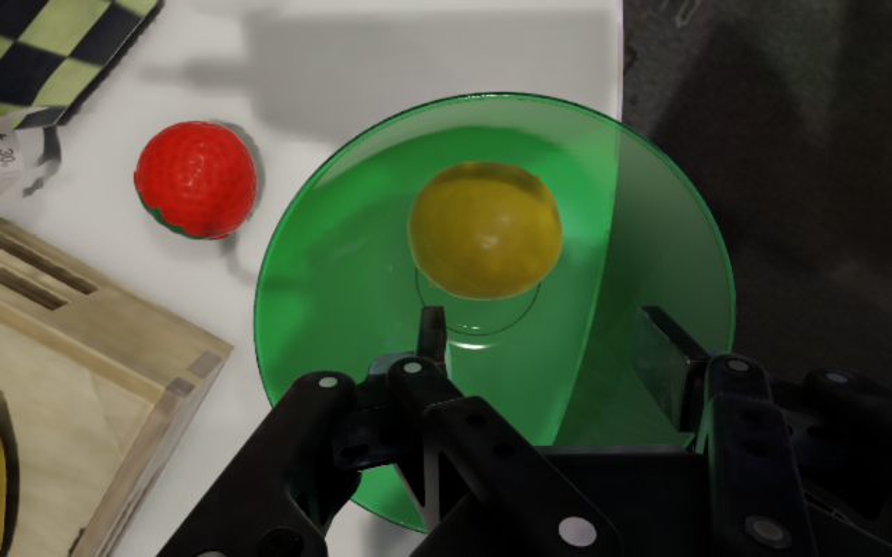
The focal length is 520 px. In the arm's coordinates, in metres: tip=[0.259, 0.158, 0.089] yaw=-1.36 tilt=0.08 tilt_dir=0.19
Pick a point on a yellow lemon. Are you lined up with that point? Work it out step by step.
Yellow lemon: at (473, 248)
Spot straight below the gripper: (519, 293)
Error right in the image ~ -0.019 m
Error up in the image ~ 0.021 m
Image right, in the arm's axes = (cos(yaw), sin(yaw)) = (cos(-1.36), sin(-1.36)) = (0.209, -0.978)
Image up, in the arm's axes = (-sin(yaw), cos(yaw)) = (0.978, 0.209)
Move = error right * image right + error up * image up = -0.019 * (0.209, -0.978) + 0.021 * (0.978, 0.209) = (0.017, 0.023) m
New position = tip + move = (0.259, 0.158) + (0.017, 0.023) = (0.276, 0.181) m
Distance to move = sqrt(0.017**2 + 0.023**2) = 0.029 m
Lined up (within 0.02 m)? 0.029 >= 0.02, so no
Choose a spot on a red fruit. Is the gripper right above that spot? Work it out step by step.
Red fruit: at (206, 165)
Spot straight below the gripper: (519, 293)
Error right in the image ~ -0.118 m
Error up in the image ~ 0.051 m
Image right, in the arm's axes = (cos(yaw), sin(yaw)) = (cos(-1.36), sin(-1.36)) = (0.209, -0.978)
Image up, in the arm's axes = (-sin(yaw), cos(yaw)) = (0.978, 0.209)
Move = error right * image right + error up * image up = -0.118 * (0.209, -0.978) + 0.051 * (0.978, 0.209) = (0.025, 0.126) m
New position = tip + move = (0.259, 0.158) + (0.025, 0.126) = (0.284, 0.284) m
Distance to move = sqrt(0.025**2 + 0.126**2) = 0.128 m
Lined up (within 0.02 m)? 0.128 >= 0.02, so no
